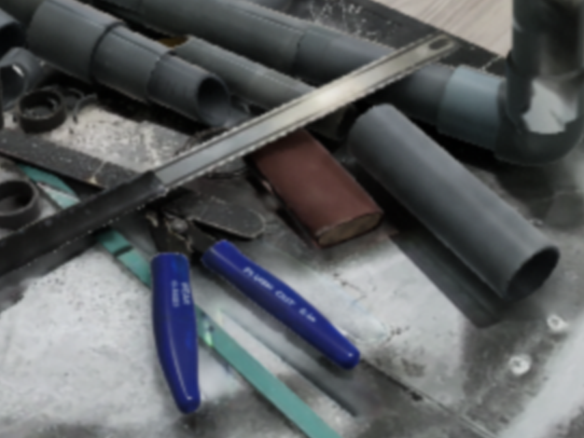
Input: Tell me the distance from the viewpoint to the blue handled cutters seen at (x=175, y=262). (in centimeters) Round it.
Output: 47 centimetres
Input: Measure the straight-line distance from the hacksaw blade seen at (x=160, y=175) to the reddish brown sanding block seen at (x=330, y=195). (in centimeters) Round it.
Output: 9 centimetres
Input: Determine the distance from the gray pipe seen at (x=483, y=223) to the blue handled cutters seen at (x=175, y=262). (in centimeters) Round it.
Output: 14 centimetres
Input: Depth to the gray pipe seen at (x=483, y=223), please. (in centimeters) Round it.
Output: 46 centimetres
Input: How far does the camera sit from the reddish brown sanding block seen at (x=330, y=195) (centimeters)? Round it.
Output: 50 centimetres
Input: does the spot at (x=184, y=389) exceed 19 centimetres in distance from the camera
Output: yep
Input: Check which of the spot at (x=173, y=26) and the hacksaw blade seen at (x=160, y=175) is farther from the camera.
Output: the spot at (x=173, y=26)
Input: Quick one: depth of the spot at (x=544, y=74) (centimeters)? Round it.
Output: 48 centimetres
